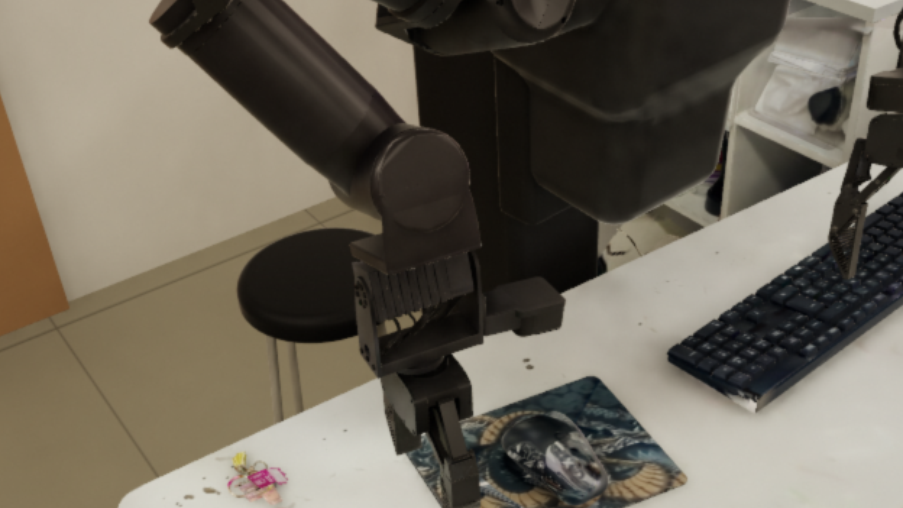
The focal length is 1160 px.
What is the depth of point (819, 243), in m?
1.403
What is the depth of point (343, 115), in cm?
84.1
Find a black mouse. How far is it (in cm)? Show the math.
Position in the image: (566, 465)
Opposite edges: (522, 420), (598, 496)
Size in pixels = sqrt((598 - 522)^2 + (496 - 420)^2) = 107 px
Physical size ≈ 11.0 cm
Distance = focal length * physical size / size in pixels = 1160 * 11.0 / 107 = 119.3 cm
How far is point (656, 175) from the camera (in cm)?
118.5
